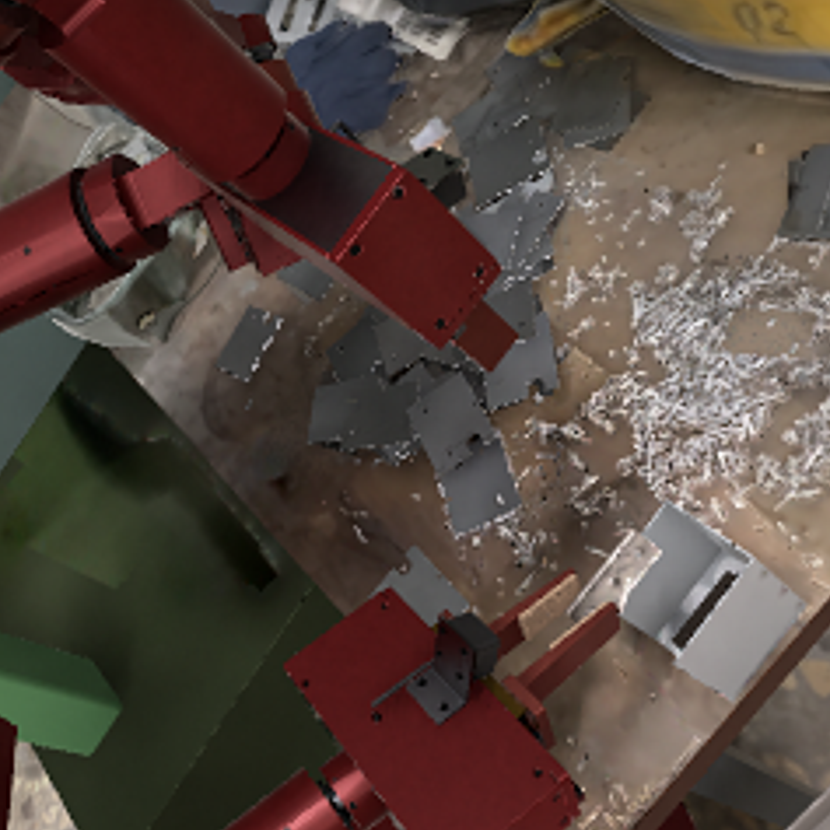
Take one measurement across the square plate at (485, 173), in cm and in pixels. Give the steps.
Real span ≈ 7.3 cm
Edge pixels: (473, 179), (544, 140)
Span in the image = √((544 - 473)² + (179 - 140)²) = 81 px
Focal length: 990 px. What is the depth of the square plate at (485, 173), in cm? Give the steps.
Depth = focal length × real span / span in the image = 990 × 7.3 / 81 = 89.2 cm
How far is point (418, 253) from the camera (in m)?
0.38
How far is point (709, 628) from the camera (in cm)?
55.4
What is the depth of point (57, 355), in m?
2.33
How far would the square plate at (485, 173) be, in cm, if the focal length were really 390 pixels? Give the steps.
Depth = focal length × real span / span in the image = 390 × 7.3 / 81 = 35.1 cm
